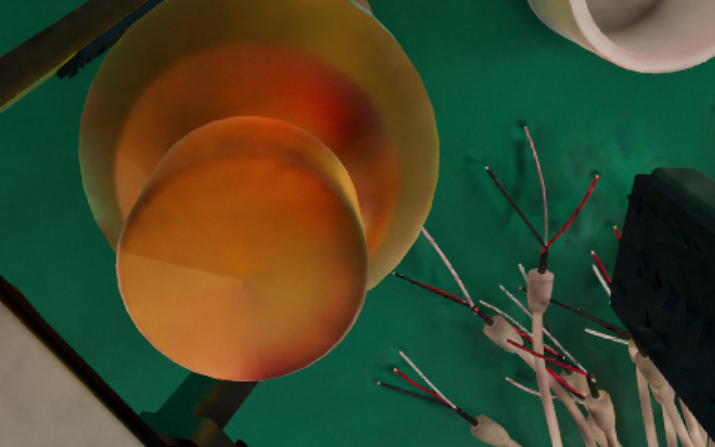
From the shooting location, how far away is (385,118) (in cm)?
13.6

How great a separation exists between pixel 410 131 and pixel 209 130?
0.145 ft

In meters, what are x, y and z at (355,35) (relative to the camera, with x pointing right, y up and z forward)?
(0.000, 0.033, 0.137)

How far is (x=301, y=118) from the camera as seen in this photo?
0.123m

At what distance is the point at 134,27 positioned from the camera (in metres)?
0.138

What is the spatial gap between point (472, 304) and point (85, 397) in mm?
205

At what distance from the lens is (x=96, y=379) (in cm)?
15.4

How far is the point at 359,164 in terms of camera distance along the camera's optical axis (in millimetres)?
129

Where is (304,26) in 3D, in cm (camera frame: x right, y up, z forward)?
(-0.9, 3.4, 13.3)

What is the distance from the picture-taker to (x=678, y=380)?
8.3 centimetres

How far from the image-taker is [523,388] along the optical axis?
34.0 centimetres

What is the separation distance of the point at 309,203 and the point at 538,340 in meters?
0.250

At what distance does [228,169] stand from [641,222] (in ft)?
0.163

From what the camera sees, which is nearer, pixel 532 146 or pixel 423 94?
pixel 423 94

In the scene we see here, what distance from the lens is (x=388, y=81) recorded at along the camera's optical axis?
13.8cm

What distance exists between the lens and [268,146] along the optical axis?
101 millimetres

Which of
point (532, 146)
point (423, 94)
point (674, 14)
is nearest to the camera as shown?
point (423, 94)

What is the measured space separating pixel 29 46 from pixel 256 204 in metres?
0.090

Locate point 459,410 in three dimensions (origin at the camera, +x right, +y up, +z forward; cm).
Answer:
(4.6, -8.5, 35.3)

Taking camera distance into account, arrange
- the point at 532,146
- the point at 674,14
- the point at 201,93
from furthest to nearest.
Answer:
1. the point at 532,146
2. the point at 674,14
3. the point at 201,93

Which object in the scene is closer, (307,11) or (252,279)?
(252,279)

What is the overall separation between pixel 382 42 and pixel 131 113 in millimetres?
46

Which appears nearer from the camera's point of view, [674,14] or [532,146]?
[674,14]
